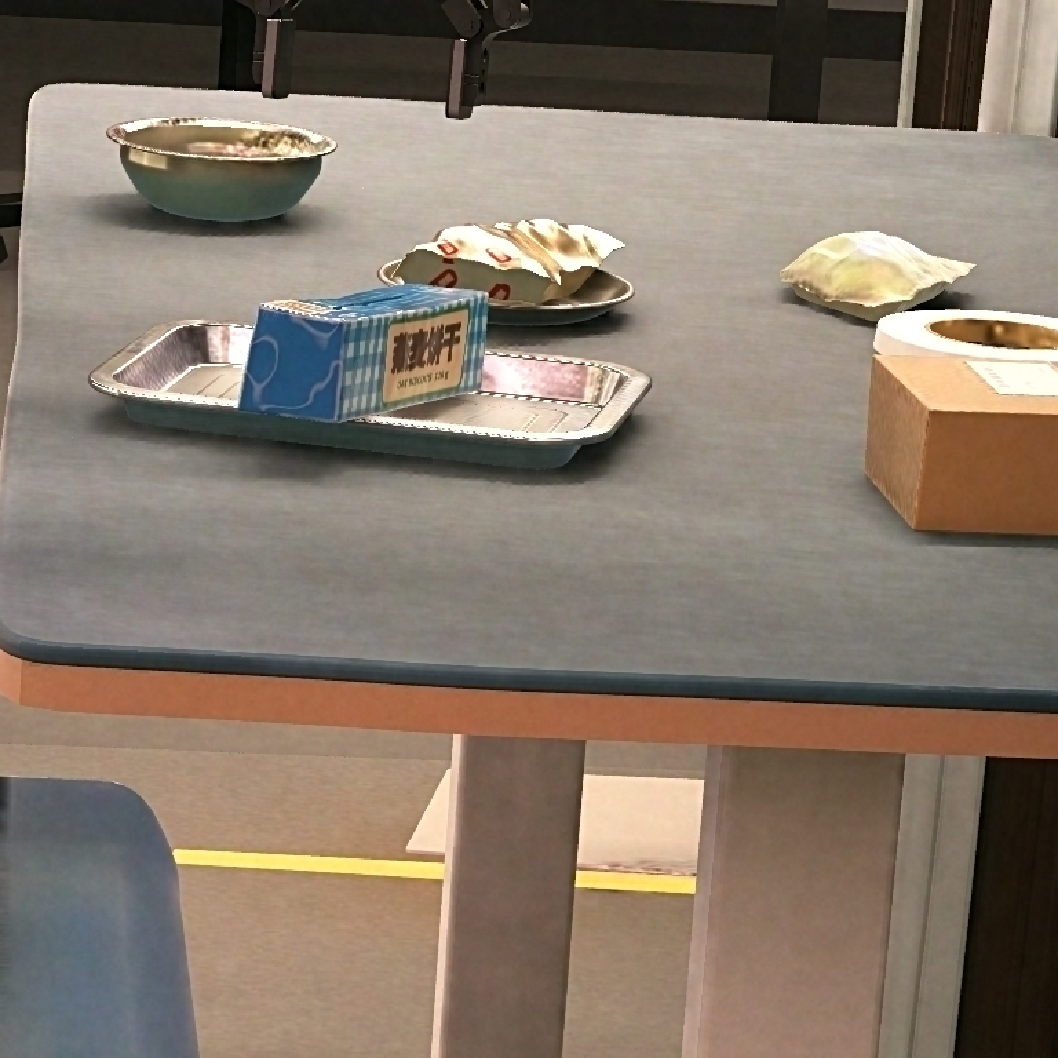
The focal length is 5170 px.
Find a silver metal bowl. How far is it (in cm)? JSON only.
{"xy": [188, 177], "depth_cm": 287.5}
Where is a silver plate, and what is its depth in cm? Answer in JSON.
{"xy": [612, 289], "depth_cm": 274.0}
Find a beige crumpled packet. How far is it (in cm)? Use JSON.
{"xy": [863, 261], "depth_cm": 277.0}
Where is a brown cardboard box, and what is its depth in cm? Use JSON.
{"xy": [995, 470], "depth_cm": 230.0}
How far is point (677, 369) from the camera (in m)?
2.61
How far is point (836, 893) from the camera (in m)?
2.24
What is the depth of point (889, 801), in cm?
222.9
